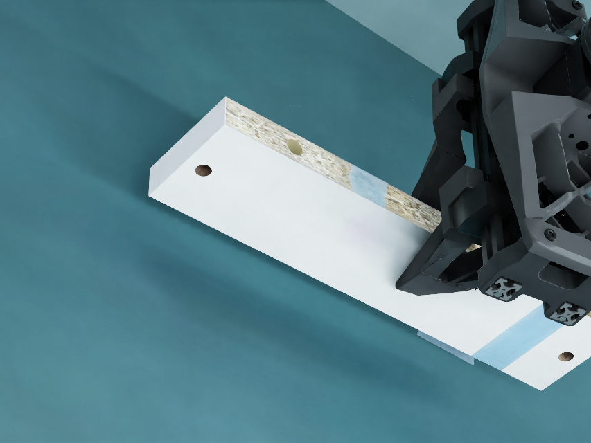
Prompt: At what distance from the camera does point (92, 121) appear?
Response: 86.8 cm

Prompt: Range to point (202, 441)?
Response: 80.8 cm

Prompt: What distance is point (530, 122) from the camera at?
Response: 75.6 cm

